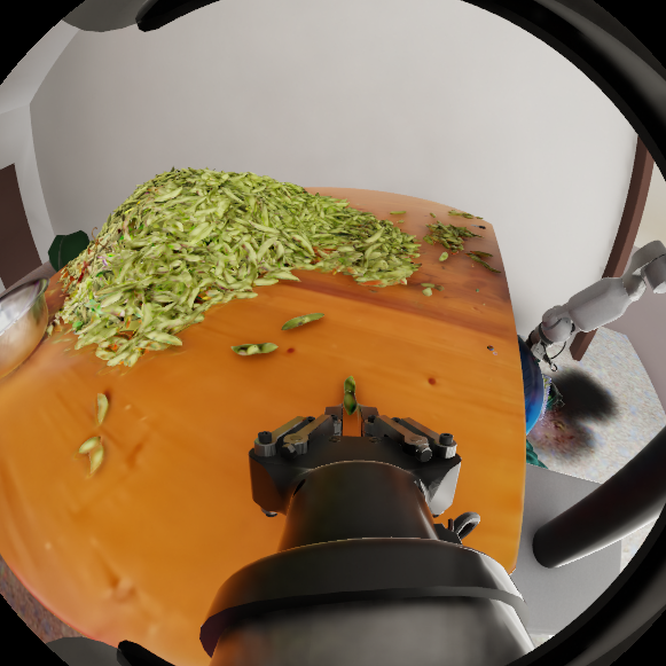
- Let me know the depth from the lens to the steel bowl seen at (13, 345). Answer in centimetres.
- 24.1 cm
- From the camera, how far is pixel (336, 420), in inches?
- 6.3 in
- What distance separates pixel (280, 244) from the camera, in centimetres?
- 41.8 cm
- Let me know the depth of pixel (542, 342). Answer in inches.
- 27.7 in
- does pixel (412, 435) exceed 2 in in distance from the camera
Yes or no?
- Yes
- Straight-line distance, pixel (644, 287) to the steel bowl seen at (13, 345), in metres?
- 1.223 m
